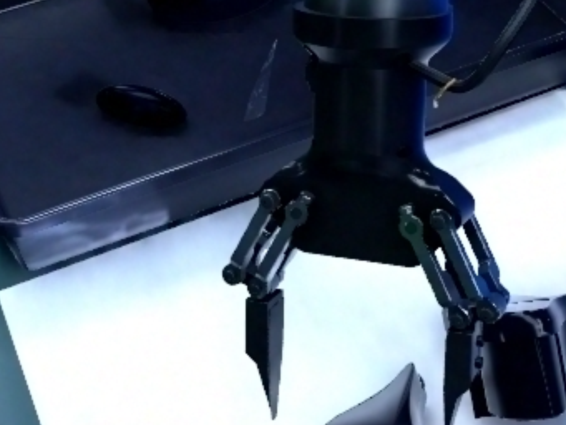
1. Find which of the point at (x=344, y=87) and the point at (x=9, y=166) lies farther from the camera. Tell me briefly.
The point at (x=9, y=166) is the farther one.
2. Along the viewing direction, how far away is the point at (x=39, y=92)? Tell me briefly.
Maybe 38.5 inches.
3. What distance separates the point at (x=402, y=45) from the camera? Tell me briefly.
22.1 inches or so.
4. Tell me the distance from the camera to the point at (x=528, y=266). Tell me briefly.
Maybe 32.7 inches.
5. please estimate depth for the point at (x=334, y=341)
Tell me briefly.
31.4 inches or so.
6. How far does the camera sit from the point at (x=170, y=261)? Tell me briefly.
33.6 inches or so.
